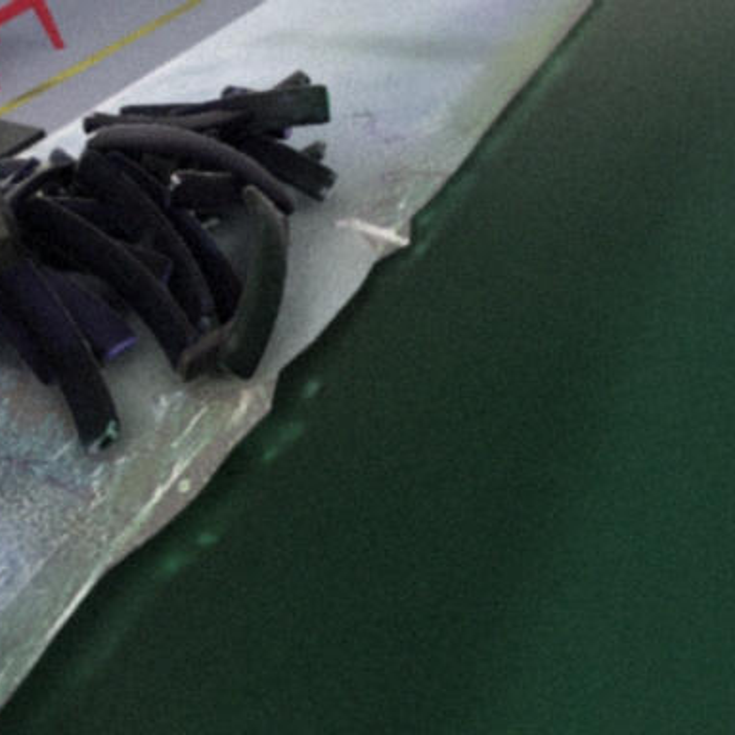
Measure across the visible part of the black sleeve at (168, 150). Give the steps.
Physical size ≈ 12.4 cm
Opposite edges: (101, 128), (287, 189)
Size in the image = √((287 - 101)² + (189 - 128)²) = 196 px
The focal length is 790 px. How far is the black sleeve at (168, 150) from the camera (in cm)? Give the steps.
Depth = focal length · physical size / size in the image = 790 · 12.4 / 196 = 50.0 cm
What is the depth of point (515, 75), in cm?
70.9
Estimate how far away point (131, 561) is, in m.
0.371
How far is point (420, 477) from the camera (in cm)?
39.3
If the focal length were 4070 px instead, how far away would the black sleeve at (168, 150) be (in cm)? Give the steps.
Depth = focal length · physical size / size in the image = 4070 · 12.4 / 196 = 257.5 cm
